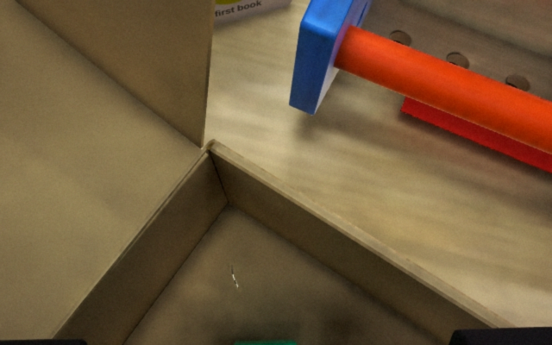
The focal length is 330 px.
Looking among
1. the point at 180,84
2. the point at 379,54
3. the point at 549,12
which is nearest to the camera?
the point at 180,84

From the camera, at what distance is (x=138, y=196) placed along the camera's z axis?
0.114 meters

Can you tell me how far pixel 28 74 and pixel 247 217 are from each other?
0.115 meters

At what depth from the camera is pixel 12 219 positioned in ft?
0.332

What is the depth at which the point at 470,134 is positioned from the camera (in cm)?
20.0

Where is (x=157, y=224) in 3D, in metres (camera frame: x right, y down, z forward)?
(-0.043, 0.019, 0.121)

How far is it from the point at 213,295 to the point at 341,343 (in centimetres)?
6.8

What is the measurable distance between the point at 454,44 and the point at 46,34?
0.231 m

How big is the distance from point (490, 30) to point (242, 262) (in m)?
0.224

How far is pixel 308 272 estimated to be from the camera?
175 mm

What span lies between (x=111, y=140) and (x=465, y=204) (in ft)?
0.617

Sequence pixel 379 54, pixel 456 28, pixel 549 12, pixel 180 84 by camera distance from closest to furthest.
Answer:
pixel 180 84, pixel 379 54, pixel 549 12, pixel 456 28

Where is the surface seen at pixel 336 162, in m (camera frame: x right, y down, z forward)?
(0.037, -0.006, 0.201)

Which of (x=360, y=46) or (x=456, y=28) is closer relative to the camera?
(x=360, y=46)

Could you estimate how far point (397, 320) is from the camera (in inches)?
6.64

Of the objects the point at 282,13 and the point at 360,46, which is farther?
the point at 282,13

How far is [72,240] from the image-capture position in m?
0.106

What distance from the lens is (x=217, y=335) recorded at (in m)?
0.161

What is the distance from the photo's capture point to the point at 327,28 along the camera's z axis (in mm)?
122

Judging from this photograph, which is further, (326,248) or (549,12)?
(549,12)

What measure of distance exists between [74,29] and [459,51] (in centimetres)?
22.4

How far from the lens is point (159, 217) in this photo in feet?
0.391

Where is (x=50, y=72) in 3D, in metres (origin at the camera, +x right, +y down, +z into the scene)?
(-0.074, -0.033, 0.110)
